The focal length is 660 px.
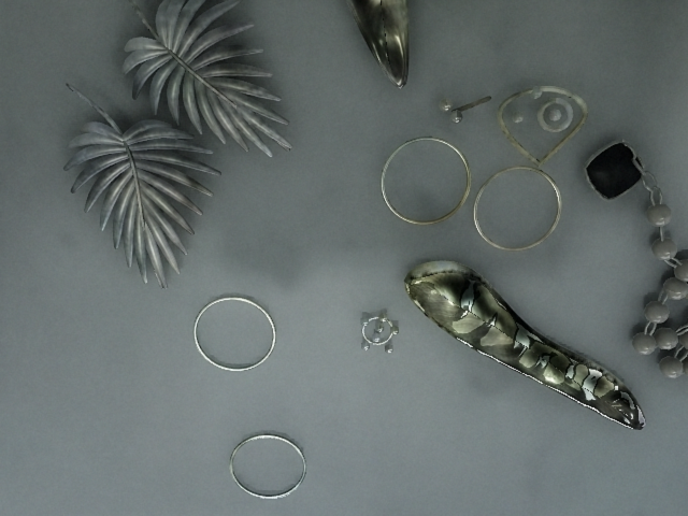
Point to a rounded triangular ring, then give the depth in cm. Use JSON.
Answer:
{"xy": [539, 89], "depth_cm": 13.5}

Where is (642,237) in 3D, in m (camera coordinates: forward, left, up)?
(0.150, -0.068, 0.005)

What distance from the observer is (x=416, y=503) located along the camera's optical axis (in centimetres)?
17.5

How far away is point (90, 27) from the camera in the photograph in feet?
0.439

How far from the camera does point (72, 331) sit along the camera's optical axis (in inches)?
6.20

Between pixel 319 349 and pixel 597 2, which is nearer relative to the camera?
pixel 597 2

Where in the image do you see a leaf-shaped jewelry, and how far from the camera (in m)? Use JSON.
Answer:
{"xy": [129, 208], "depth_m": 0.142}

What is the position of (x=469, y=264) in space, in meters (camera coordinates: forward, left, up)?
(0.152, -0.029, -0.002)

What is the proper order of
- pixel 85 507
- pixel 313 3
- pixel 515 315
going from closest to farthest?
1. pixel 313 3
2. pixel 515 315
3. pixel 85 507

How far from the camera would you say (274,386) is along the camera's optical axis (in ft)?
0.534

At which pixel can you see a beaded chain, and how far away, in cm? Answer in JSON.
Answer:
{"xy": [619, 167], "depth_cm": 14.1}

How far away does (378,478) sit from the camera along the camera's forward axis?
0.173 metres

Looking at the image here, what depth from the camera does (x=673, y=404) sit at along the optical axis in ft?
0.542

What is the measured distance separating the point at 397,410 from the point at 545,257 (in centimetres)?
5.3

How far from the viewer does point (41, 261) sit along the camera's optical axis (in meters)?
0.151

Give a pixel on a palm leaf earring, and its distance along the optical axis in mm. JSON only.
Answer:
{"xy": [174, 40], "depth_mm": 130}

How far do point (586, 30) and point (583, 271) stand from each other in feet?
0.175

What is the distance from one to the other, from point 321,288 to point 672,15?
9.4cm

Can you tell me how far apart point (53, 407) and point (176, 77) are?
0.090 meters

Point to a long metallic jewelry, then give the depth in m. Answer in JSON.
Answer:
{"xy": [491, 328], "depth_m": 0.155}

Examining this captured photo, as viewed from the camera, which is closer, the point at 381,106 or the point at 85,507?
the point at 381,106

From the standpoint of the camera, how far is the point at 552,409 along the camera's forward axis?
16.5cm
